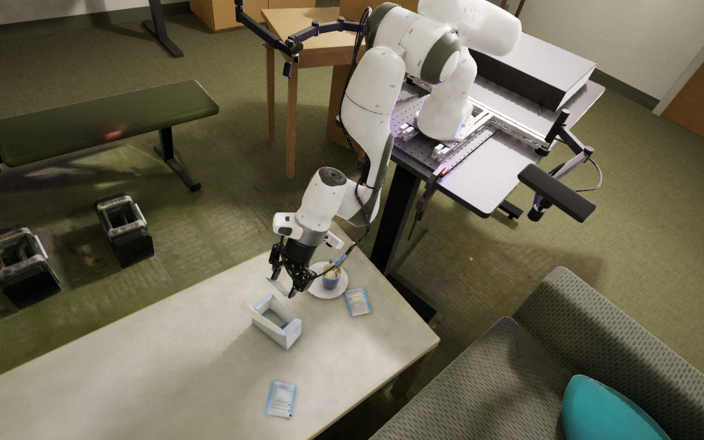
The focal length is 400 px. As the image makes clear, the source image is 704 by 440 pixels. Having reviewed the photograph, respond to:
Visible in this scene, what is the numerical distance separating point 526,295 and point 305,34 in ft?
5.005

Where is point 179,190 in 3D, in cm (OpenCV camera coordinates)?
(-89.6, -15.6, 209.5)

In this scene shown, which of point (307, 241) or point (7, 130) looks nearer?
point (307, 241)

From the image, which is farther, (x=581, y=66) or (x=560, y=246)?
(x=560, y=246)

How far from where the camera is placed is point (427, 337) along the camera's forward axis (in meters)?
1.209

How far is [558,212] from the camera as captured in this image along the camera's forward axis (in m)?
2.395

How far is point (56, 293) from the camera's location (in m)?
1.619

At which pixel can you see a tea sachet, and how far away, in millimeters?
(282, 396), 1034 millimeters

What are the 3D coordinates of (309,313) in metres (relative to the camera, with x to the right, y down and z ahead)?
(-0.127, 0.280, 1.209)

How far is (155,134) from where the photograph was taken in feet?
7.755

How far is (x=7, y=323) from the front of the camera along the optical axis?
151.9 centimetres

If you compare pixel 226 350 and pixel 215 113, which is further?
pixel 215 113

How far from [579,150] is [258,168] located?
5.385 ft

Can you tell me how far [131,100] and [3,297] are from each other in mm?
943

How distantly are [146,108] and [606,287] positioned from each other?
2364 millimetres

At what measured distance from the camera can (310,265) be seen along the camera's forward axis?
4.347ft

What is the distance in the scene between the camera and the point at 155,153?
88.73 inches

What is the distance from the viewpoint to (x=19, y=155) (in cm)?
148.4
